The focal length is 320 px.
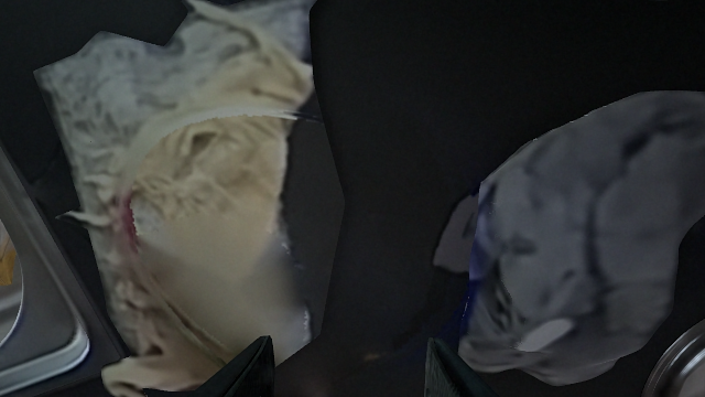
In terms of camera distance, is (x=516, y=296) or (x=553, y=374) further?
(x=553, y=374)

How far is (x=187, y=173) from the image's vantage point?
185 mm

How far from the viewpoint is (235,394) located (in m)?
0.063

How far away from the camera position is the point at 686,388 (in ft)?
0.673

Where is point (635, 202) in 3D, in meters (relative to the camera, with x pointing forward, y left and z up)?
(0.150, -0.131, -0.002)

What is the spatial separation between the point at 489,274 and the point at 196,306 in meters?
0.178

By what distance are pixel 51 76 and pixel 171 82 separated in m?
0.071

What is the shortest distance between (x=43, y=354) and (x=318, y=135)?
0.250 meters

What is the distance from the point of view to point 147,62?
17.8 cm

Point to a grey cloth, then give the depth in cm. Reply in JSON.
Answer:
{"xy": [560, 239], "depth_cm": 15.7}

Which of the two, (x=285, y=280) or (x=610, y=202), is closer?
(x=610, y=202)

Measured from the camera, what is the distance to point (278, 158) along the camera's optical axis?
0.186 m

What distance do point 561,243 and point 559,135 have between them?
5.2cm

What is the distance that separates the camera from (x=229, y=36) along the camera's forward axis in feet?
0.576

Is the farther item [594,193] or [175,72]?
[175,72]

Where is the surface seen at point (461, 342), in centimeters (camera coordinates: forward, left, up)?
(20.3, -6.8, -9.0)

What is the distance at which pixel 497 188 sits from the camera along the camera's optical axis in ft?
0.574

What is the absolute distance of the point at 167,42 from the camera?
0.177 m
